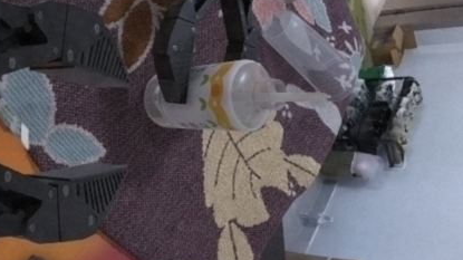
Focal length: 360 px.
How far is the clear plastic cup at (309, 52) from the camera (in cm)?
57.4
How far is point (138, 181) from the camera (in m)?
0.36
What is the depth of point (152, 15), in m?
0.38
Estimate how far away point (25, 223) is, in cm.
10.4
